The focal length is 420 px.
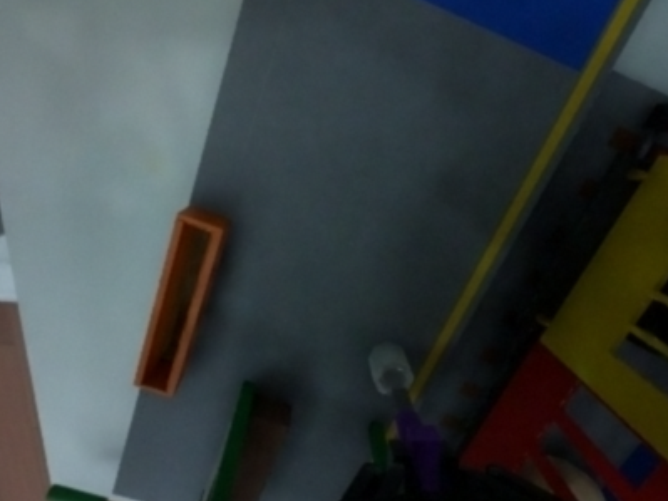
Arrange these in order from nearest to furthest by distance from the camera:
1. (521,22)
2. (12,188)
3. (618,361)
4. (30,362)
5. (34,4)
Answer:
(618,361) < (521,22) < (34,4) < (12,188) < (30,362)

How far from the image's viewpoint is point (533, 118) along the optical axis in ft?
0.745

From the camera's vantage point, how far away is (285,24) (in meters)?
0.210

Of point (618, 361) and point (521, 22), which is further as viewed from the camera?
point (521, 22)

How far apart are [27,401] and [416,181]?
4.540ft

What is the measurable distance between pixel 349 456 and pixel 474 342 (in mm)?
122

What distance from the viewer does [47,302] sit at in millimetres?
286

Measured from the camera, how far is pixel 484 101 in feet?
0.734

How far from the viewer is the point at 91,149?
0.262m

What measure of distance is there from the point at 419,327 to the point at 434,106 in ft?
0.407

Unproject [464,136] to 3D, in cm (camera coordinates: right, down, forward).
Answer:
(6.7, -5.7, 22.8)

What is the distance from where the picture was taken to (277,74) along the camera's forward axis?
0.215 meters

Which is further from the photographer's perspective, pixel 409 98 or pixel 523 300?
pixel 523 300

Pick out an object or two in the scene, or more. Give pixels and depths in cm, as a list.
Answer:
- broom [79, 500]: 29.1 cm
- purple t-shaped toy [417, 439]: 16.1 cm

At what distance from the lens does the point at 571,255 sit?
0.233m

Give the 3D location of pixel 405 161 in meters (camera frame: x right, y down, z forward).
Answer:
(0.037, -0.045, 0.229)

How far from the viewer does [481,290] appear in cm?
25.1

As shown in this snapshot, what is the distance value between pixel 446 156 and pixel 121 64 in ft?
0.635
